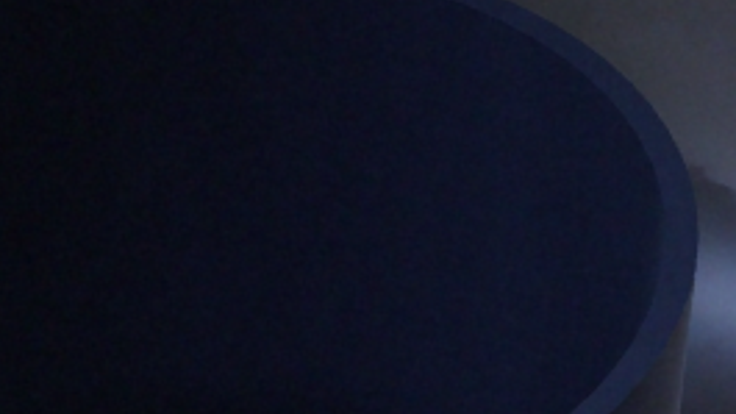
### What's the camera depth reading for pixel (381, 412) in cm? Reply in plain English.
Looks like 71.3 centimeters.

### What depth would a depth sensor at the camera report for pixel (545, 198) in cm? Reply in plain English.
About 68.6 centimeters from the camera.

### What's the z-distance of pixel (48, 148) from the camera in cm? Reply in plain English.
Maybe 70.0 centimeters.

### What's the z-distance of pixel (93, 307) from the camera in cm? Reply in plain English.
71.0 centimeters.

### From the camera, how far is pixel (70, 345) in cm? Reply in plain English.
Roughly 71.2 centimeters.

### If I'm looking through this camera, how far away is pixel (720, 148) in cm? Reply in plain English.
That's 72.0 centimeters.

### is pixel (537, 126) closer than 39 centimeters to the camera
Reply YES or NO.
NO

